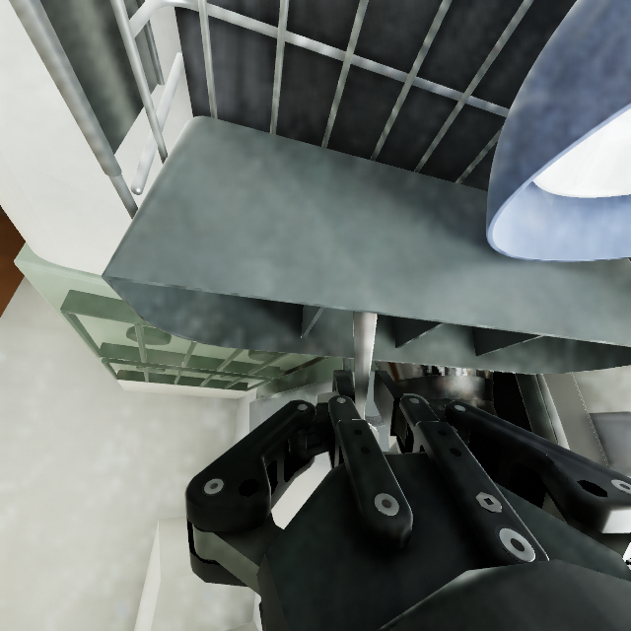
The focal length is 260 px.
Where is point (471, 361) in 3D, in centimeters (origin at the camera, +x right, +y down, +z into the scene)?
(12.2, 3.6, 19.9)

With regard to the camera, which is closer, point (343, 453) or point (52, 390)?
point (343, 453)

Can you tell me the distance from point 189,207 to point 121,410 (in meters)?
1.805

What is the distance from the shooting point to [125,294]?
10.0 cm

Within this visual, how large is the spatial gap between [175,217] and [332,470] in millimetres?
112

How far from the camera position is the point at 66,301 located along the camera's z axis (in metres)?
0.378

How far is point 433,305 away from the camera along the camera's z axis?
116mm

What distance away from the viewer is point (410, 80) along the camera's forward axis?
0.119m

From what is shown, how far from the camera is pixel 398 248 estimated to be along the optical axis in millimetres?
126

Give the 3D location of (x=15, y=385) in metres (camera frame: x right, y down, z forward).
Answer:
(-1.506, 0.354, 1.281)

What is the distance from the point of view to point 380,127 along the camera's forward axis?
6.37 inches

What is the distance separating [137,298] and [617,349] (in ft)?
0.997

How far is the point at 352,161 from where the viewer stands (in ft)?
0.480

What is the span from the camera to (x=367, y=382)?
0.154 m

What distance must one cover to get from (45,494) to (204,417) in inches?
28.96

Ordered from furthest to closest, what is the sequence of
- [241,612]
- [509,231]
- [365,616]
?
[241,612] > [509,231] > [365,616]

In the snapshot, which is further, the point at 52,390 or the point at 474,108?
the point at 52,390
